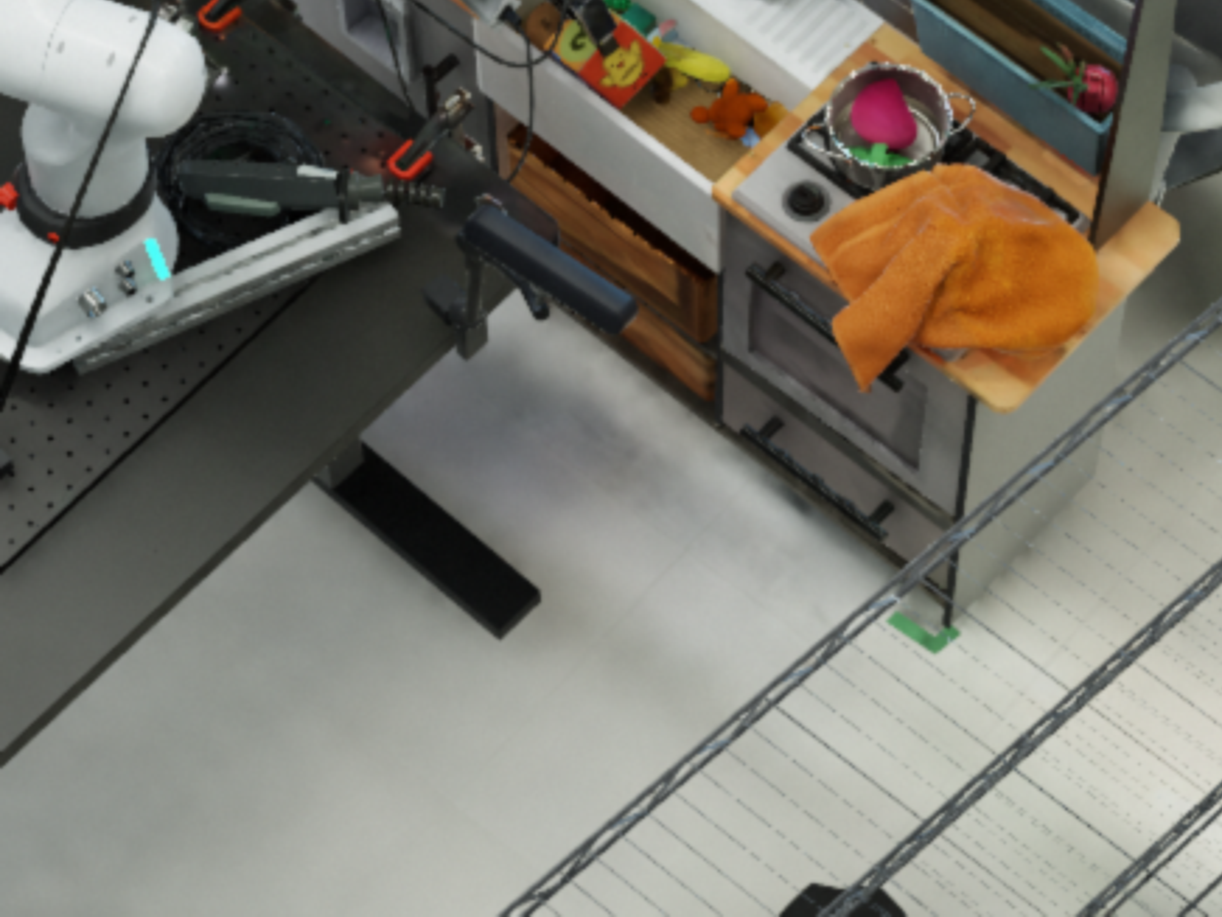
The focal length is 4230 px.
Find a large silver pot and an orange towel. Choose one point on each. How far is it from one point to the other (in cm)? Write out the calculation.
Large silver pot: pixel (929, 99), depth ≈ 433.7 cm
Orange towel: pixel (985, 259), depth ≈ 417.1 cm
Difference in the image plane ≈ 16.8 cm
Depth difference = 433.7 − 417.1 = 16.6 cm
Total distance = √(difference in the image plane² + depth difference²) = √(16.8² + 16.6²) = 23.6 cm
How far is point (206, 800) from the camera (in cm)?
460.8
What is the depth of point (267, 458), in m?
4.032
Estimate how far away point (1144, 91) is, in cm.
411.8
